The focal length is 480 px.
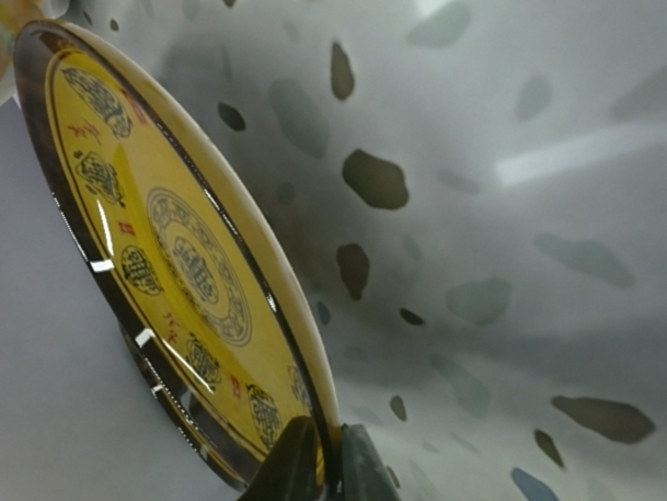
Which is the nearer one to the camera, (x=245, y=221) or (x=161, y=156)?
(x=245, y=221)

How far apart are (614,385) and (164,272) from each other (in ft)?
0.474

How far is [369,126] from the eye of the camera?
0.112 metres

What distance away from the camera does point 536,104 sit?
0.271 feet

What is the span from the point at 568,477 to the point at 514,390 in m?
0.026

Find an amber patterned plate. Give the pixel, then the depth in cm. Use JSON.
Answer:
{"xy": [214, 265], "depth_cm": 13.8}

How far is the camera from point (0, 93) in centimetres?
17.3

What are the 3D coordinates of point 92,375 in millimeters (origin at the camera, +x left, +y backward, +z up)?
(185, -373, -96)

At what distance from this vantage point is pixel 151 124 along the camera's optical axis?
12.3 cm

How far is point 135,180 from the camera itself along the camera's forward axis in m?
0.154

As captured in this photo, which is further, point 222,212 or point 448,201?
point 448,201

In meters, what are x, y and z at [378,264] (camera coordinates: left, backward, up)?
(-0.013, -0.135, -0.004)

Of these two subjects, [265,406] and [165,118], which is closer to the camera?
[165,118]

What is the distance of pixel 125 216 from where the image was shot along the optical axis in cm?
18.1

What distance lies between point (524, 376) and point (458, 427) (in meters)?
0.038

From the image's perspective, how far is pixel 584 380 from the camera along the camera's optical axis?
10.4 cm

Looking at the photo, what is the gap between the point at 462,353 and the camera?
0.419 feet

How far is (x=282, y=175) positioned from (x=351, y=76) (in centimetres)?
4.6
